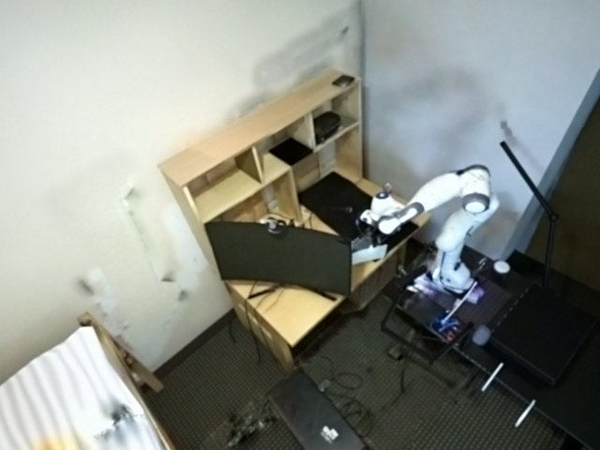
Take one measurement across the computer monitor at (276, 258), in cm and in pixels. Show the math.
Physical span ≈ 72.5 cm
Endpoints: (213, 256), (352, 261)
Span in the image = sqrt((352 - 213)^2 + (261 - 256)^2) = 139 px
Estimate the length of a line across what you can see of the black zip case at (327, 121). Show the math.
Physical span ≈ 16.2 cm
Endpoints: (326, 111), (329, 137)
Span in the image = sqrt((329 - 326)^2 + (137 - 111)^2) = 26 px
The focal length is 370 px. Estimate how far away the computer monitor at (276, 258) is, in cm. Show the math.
Depth = focal length * physical span / span in the image = 370 * 72.5 / 139 = 193.0 cm
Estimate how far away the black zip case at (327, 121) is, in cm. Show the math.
Depth = focal length * physical span / span in the image = 370 * 16.2 / 26 = 230.5 cm
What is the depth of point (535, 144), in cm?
198.4
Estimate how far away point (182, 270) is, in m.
2.324
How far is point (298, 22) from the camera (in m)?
2.037
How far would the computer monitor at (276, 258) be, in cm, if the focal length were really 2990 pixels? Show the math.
Depth = focal length * physical span / span in the image = 2990 * 72.5 / 139 = 1559.5 cm
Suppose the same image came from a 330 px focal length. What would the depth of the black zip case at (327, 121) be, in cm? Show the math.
Depth = focal length * physical span / span in the image = 330 * 16.2 / 26 = 205.6 cm
